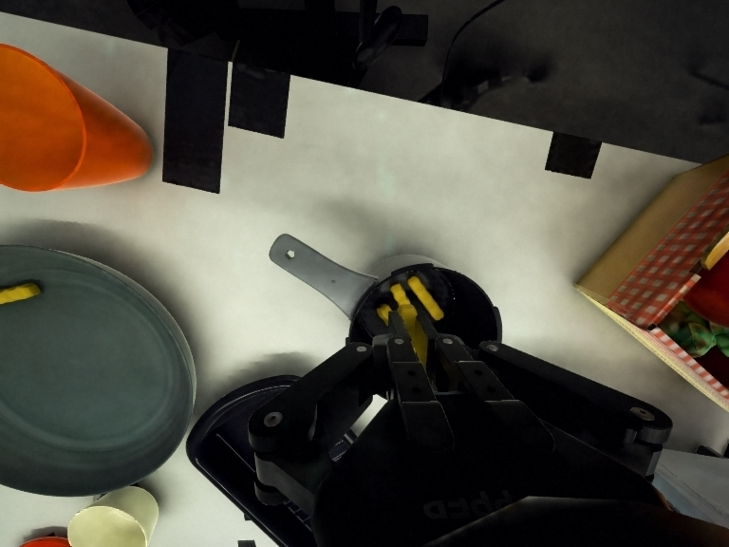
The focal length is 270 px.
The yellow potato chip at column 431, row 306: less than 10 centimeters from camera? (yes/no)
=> no
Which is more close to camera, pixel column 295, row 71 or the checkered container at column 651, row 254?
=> checkered container at column 651, row 254
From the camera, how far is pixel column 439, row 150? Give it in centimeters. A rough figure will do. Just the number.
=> 25
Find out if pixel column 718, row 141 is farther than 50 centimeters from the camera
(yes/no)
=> yes
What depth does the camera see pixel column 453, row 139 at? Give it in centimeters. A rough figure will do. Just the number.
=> 25
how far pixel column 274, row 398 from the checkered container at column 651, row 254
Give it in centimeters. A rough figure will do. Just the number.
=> 30
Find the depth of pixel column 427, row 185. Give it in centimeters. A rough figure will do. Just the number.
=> 25
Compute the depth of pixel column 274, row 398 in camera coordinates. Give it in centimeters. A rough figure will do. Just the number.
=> 9
